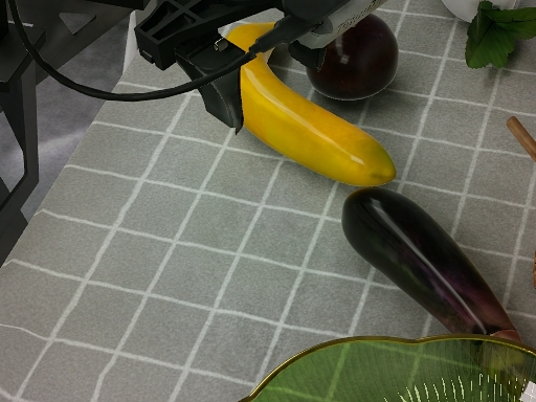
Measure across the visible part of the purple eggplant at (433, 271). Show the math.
Real size ≈ 3.9 cm
Edge pixels: (411, 298), (457, 244)
Apparent size = √((457 - 411)² + (298 - 244)²) = 71 px
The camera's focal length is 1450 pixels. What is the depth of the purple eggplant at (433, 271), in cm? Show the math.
Depth = focal length · real size / apparent size = 1450 · 3.9 / 71 = 79.6 cm
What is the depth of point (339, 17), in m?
0.683
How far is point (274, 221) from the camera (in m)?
0.869
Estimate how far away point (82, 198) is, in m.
0.881
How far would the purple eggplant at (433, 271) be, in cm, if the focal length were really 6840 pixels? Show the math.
Depth = focal length · real size / apparent size = 6840 · 3.9 / 71 = 375.7 cm
